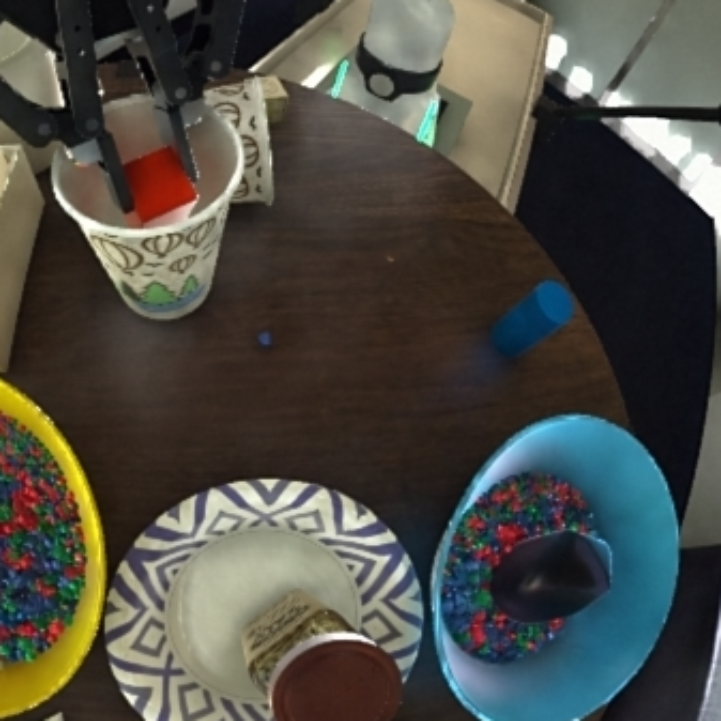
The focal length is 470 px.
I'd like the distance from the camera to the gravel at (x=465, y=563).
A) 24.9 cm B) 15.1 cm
A)

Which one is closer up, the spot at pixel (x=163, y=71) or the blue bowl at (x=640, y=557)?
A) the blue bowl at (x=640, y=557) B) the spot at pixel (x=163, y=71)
B)

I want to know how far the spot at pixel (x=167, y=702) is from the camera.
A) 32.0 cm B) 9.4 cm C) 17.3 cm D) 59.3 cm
C)

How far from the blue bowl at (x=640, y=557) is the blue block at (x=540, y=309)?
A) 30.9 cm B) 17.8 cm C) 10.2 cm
B)

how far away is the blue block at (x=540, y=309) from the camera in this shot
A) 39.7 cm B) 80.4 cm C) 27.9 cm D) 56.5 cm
C)

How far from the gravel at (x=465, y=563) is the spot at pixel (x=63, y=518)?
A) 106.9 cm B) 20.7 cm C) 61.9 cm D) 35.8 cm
B)

